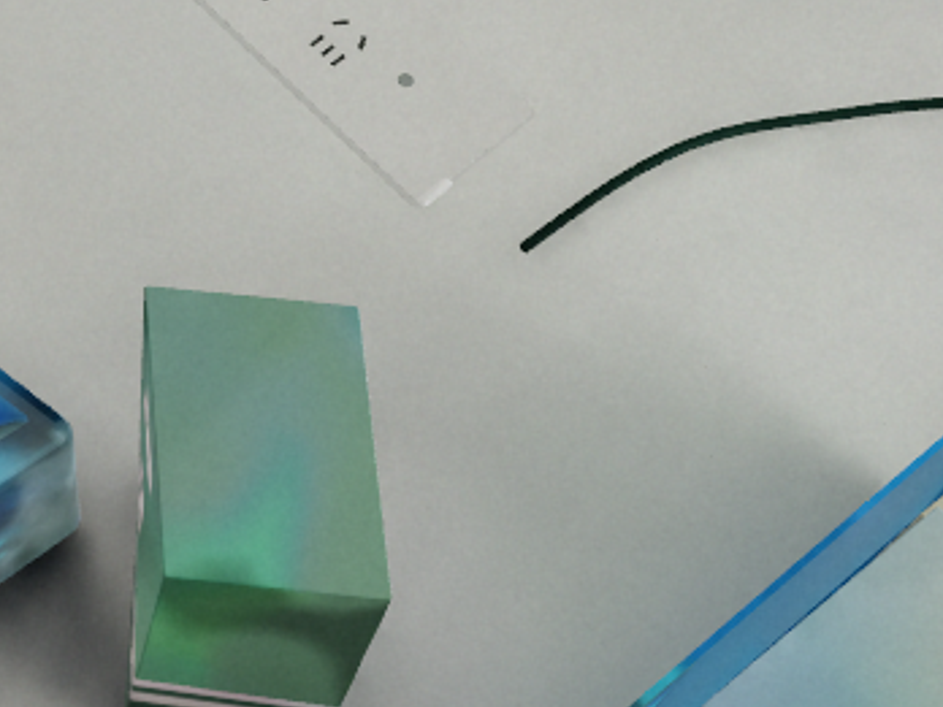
Operator: how long the green carton at x=302, y=600 in real life
I need it in cm. Round it.
Robot: 13
